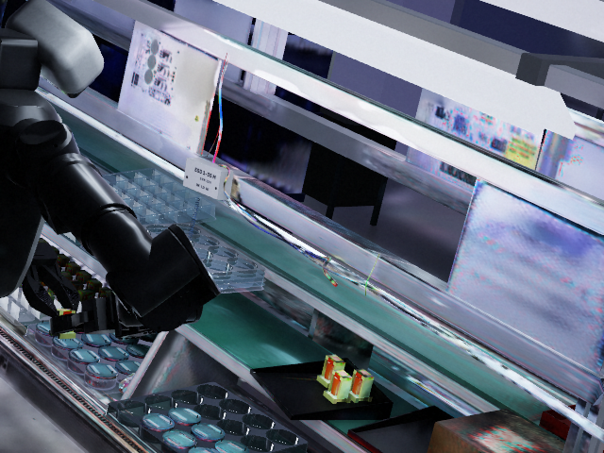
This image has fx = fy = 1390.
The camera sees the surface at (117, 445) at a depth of 2.49m.
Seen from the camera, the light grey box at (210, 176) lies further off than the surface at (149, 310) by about 0.53m.
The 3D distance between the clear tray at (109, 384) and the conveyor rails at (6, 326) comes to 0.32m.
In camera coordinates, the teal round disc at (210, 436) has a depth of 2.45m.
